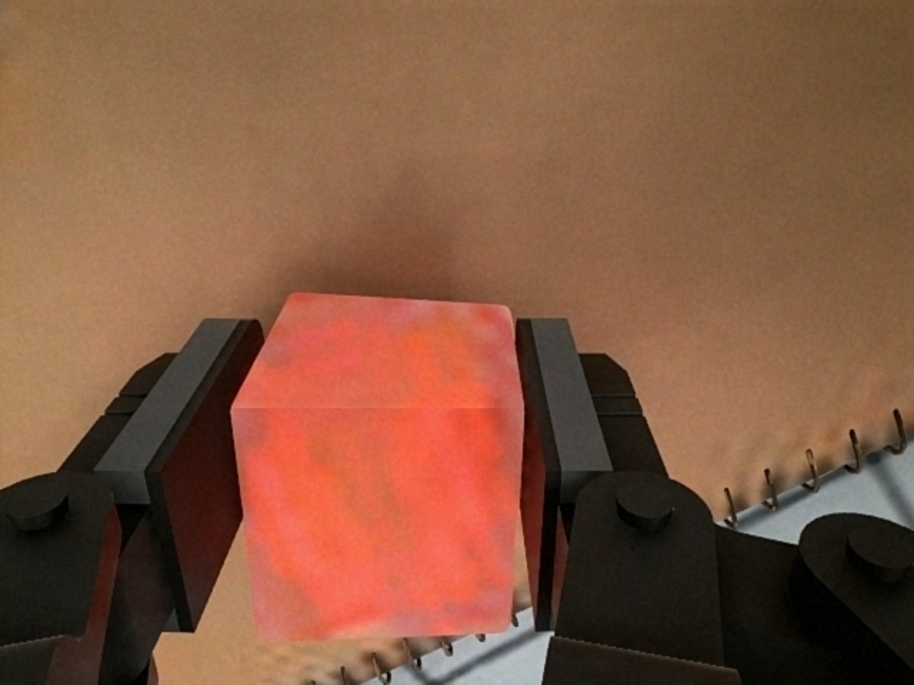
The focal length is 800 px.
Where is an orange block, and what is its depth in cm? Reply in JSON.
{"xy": [434, 480], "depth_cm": 10.3}
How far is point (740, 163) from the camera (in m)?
0.12
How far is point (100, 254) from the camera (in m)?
0.13
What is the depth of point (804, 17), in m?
0.12
